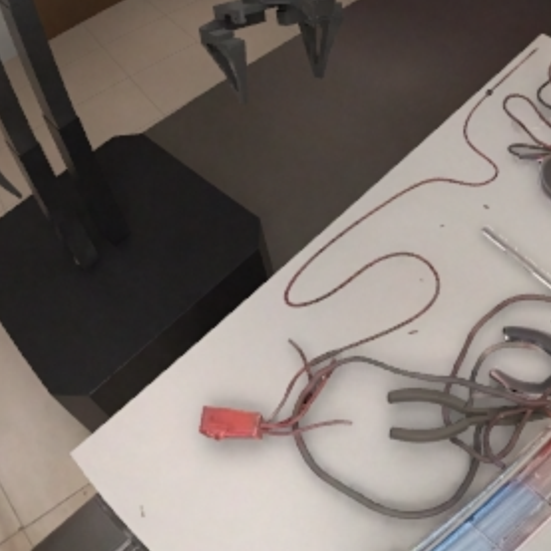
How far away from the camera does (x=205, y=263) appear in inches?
51.44

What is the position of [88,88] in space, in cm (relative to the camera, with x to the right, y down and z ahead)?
(-75.0, -68.7, 219.5)

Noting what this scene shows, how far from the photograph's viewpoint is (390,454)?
0.447 meters

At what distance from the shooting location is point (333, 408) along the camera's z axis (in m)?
0.478

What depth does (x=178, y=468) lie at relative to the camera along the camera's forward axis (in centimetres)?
46.7

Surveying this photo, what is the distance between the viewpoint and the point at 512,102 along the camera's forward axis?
2.152 ft

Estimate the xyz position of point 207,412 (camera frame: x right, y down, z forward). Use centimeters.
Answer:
(-5.5, 10.8, 46.4)

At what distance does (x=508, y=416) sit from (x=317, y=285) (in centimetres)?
20.8

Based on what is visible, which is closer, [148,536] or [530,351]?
[148,536]

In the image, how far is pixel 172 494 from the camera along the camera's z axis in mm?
455

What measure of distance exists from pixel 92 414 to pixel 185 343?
260mm

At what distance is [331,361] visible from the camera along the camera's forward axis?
1.650 feet

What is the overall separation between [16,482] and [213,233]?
0.774 metres

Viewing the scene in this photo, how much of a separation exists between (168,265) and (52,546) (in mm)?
900

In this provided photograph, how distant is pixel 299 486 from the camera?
44.5cm

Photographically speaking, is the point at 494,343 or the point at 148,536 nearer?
the point at 148,536
